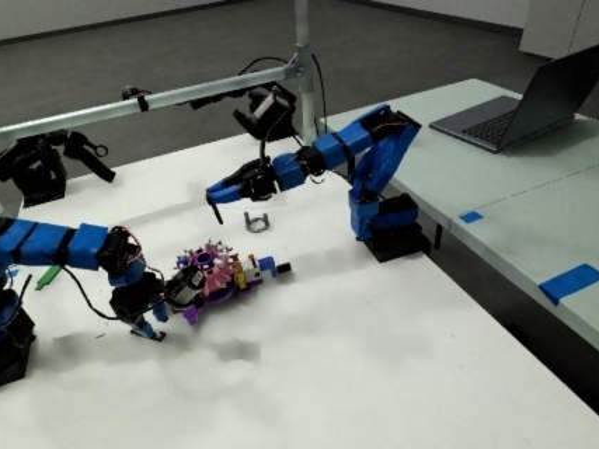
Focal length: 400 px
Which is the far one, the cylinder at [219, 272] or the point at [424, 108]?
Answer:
the point at [424, 108]
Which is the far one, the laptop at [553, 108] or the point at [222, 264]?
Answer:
the laptop at [553, 108]
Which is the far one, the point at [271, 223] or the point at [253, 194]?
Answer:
the point at [271, 223]
